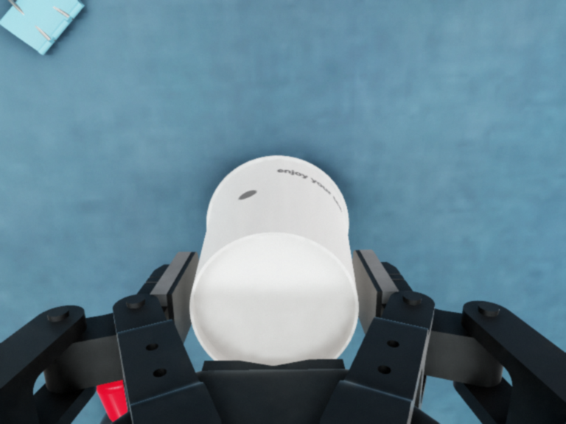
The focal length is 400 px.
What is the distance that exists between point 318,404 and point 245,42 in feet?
0.585

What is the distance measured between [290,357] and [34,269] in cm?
18.1

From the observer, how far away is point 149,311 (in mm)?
106

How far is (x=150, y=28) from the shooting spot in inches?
7.84

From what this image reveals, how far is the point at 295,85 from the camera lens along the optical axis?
20.8cm

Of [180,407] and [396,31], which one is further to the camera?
[396,31]

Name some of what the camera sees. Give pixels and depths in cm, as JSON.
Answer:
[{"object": "white paper cup", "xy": [297, 228], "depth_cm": 12.3}]

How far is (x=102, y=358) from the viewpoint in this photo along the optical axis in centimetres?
10.5

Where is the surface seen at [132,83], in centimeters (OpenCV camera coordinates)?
(-7.8, -6.7, 20.7)

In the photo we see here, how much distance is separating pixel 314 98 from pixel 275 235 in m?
0.112

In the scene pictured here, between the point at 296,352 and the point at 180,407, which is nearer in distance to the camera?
the point at 180,407

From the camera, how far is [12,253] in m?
0.232

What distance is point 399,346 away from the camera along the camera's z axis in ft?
0.269

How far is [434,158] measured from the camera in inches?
8.67

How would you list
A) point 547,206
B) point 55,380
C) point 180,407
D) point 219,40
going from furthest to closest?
point 547,206, point 219,40, point 55,380, point 180,407

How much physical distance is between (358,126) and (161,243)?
13.0 cm

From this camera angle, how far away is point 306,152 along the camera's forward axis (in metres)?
0.218

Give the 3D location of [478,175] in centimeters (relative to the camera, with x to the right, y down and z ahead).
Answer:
(11.0, -2.0, 22.3)
